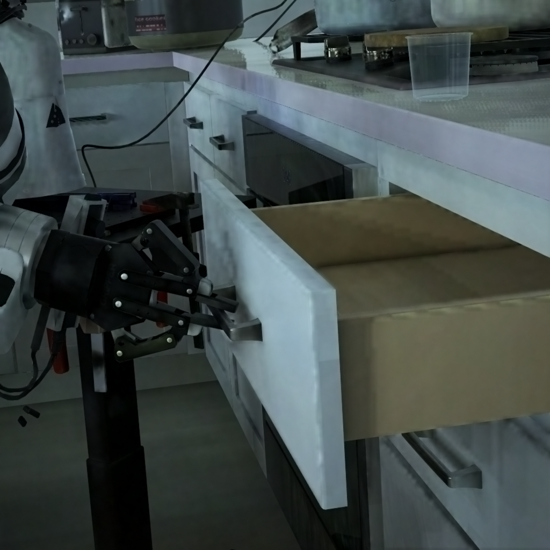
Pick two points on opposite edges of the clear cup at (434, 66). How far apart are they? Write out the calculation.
Real size ≈ 6.0 cm
Opposite edges: (410, 68), (469, 64)
Apparent size = √((469 − 410)² + (68 − 64)²) = 59 px
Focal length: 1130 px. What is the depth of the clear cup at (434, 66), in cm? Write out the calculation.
Distance from the camera = focal length × real size ÷ apparent size = 1130 × 6.0 ÷ 59 = 114.9 cm
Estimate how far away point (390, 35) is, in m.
1.348
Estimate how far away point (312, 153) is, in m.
1.507
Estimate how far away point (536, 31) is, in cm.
157.4
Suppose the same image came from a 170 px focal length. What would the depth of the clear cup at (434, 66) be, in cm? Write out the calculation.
Distance from the camera = focal length × real size ÷ apparent size = 170 × 6.0 ÷ 59 = 17.3 cm
